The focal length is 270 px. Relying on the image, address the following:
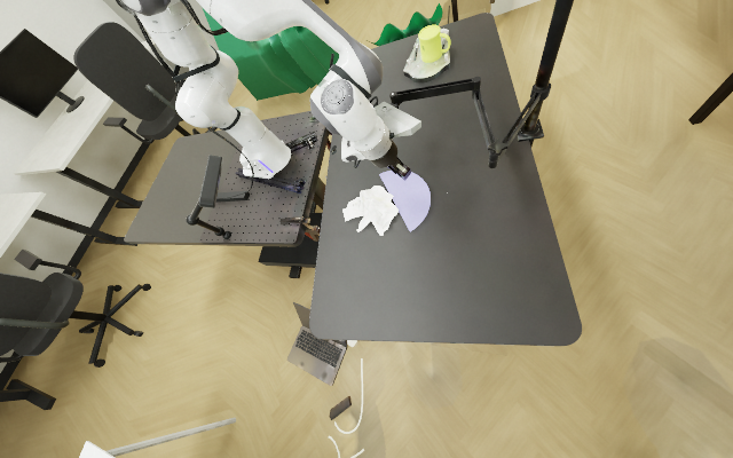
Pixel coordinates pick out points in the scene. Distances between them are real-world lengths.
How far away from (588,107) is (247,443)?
2725mm

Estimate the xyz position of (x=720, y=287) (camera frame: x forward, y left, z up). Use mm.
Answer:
(1080, -1442, -240)

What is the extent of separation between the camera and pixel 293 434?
1370 millimetres

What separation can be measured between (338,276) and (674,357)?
53.45 inches

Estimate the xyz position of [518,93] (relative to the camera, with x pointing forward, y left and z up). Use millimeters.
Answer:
(1794, -1026, 917)

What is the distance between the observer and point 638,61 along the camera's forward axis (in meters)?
1.607

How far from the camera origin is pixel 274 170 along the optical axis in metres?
1.036

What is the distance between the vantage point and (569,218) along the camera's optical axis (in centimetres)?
137.0

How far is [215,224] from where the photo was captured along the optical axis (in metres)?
1.103

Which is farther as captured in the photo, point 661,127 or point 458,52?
point 661,127

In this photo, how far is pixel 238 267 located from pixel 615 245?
224.3cm

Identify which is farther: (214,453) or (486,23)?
(214,453)

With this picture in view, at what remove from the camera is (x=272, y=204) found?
1.048m

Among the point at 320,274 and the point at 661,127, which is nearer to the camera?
the point at 320,274

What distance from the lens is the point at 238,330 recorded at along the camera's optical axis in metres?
1.734

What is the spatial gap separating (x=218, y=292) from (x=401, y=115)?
1.879 metres

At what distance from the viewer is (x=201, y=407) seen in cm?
159.8
